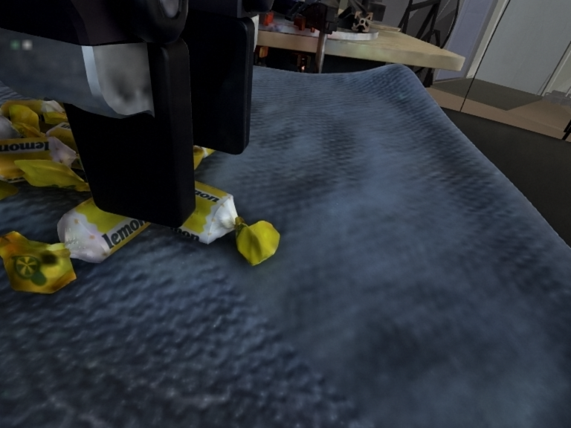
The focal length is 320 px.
[INFO] the spot at (x=409, y=177) → the sweet at pixel (x=218, y=210) length (inches): 4.1
[INFO] depth reading for the sweet at pixel (x=218, y=210) (inches): 3.5
[INFO] the spot at (x=538, y=321) depth (inches): 3.6
[INFO] the spot at (x=554, y=239) ↔ the spot at (x=438, y=256) distance (inches): 1.9
[INFO] which farther the spot at (x=256, y=148) or the spot at (x=438, y=256): spot at (x=256, y=148)
